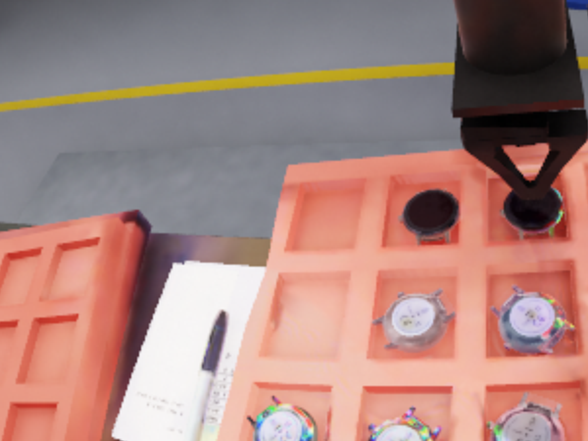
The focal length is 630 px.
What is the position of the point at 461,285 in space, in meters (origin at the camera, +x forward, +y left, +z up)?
(0.392, -0.107, -0.043)

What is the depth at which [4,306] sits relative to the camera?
57.6 centimetres

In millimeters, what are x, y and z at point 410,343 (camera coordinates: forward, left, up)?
(381, -71, -78)

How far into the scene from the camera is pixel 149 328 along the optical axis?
57.0cm

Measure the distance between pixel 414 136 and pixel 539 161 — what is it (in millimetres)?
1325

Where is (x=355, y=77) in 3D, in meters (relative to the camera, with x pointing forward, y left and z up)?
(1.988, -0.196, 0.464)

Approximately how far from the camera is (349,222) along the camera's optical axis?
47.3cm

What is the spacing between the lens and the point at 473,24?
0.28 m

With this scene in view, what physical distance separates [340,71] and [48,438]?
1.74 metres

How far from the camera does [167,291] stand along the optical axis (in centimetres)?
59.1

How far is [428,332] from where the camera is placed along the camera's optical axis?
1.249 feet

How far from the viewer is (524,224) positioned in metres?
0.40

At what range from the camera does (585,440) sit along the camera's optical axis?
301mm

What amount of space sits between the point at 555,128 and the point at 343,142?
1525 millimetres

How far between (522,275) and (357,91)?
1613 mm

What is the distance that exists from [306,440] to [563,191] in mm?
243

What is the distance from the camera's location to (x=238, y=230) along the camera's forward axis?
173.1 cm

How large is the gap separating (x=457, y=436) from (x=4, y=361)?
423 mm
